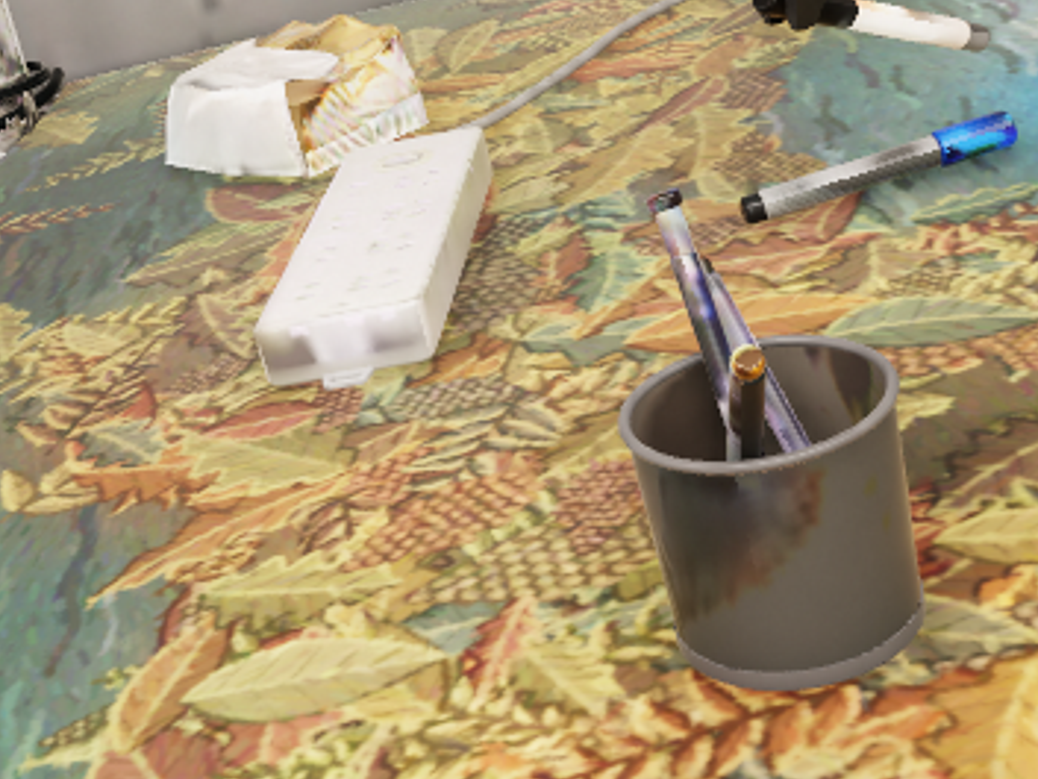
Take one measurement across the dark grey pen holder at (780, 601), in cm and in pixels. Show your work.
Physical size ≈ 7.6 cm
Opposite edges: (656, 546), (905, 484)
Size in pixels = sqrt((905 - 656)^2 + (546 - 484)^2) = 257 px
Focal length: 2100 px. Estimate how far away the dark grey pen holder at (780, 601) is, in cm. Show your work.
Depth = focal length * physical size / size in pixels = 2100 * 7.6 / 257 = 62.1 cm
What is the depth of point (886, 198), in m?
0.96
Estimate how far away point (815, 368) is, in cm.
66.7
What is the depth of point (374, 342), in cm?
91.7
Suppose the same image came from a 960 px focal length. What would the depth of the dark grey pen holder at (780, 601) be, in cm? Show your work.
Depth = focal length * physical size / size in pixels = 960 * 7.6 / 257 = 28.4 cm
